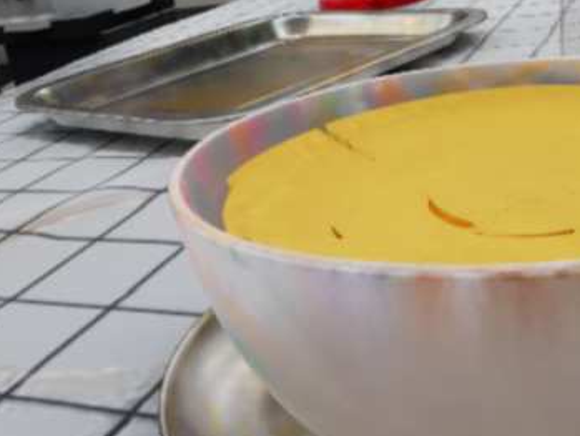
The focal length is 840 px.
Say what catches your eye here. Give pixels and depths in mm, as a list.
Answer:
- bowl (487, 388): 108 mm
- silver metal tray (158, 80): 552 mm

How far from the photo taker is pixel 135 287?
257 mm

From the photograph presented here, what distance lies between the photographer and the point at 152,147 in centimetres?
41.2

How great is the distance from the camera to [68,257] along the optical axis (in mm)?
289

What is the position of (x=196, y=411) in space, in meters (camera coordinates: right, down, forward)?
(-0.020, 0.041, 0.175)

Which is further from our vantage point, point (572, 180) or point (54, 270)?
point (54, 270)

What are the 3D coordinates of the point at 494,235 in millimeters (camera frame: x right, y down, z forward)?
(34, 3, 141)

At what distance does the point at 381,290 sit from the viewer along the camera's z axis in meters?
0.105

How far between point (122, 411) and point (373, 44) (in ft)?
1.382

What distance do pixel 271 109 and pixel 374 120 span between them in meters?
0.025

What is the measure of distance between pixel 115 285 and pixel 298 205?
118 mm

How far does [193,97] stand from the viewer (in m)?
0.492

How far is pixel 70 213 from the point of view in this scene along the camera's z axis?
32.6 cm

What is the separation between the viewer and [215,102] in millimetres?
472

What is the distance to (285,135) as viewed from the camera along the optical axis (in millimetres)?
194

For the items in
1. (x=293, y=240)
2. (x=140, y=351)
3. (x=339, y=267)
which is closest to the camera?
(x=339, y=267)

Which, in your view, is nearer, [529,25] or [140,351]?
[140,351]
